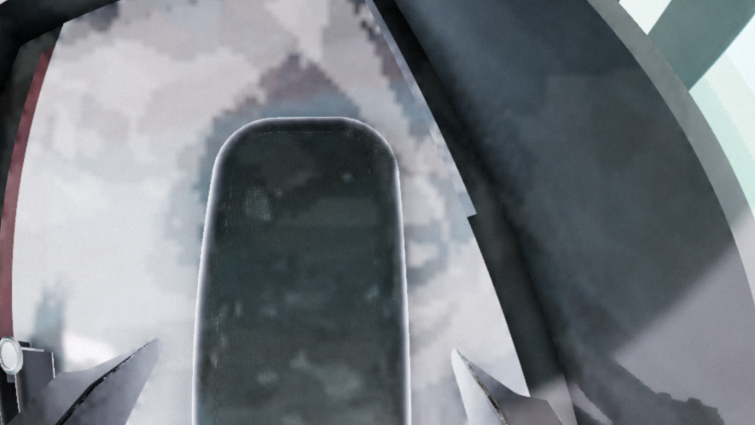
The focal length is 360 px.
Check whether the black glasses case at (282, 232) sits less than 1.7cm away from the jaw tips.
No

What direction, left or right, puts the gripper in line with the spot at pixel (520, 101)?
right

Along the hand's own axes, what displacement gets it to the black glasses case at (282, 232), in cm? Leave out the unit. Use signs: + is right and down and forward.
[-0.5, -3.5, 0.7]

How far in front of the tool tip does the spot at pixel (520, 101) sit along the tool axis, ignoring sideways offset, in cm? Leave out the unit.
3.7

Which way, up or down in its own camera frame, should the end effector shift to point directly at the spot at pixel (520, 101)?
up

